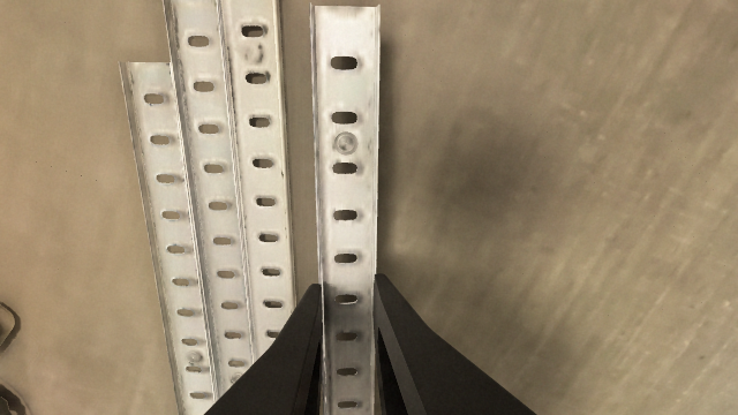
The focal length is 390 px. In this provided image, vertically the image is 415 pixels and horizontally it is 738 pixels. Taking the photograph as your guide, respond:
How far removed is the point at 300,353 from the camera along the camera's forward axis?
74 millimetres

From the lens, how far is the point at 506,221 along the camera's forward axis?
5.12 inches

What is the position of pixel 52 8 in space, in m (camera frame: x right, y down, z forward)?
(-0.095, -0.060, 0.117)

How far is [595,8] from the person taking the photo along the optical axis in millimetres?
109

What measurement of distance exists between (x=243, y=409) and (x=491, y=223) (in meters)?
0.097

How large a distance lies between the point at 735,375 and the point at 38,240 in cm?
26.0

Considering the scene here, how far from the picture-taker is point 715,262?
130 millimetres

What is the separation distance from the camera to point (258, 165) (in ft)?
0.422

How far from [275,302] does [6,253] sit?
101mm

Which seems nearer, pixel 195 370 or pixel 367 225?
pixel 367 225

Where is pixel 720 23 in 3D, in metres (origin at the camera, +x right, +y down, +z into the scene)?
(0.098, -0.051, 0.109)

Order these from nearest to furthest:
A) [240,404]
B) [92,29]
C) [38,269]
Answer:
[240,404], [92,29], [38,269]

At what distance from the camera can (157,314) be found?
0.149 meters

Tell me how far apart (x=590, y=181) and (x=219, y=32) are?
0.401 feet

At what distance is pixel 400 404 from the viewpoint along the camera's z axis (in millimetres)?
93

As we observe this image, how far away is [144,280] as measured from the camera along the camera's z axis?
0.474 ft

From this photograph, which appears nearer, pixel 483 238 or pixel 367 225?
pixel 367 225

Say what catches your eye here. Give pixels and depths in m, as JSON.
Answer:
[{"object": "white slotted strip", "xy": [355, 95], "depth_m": 0.097}]
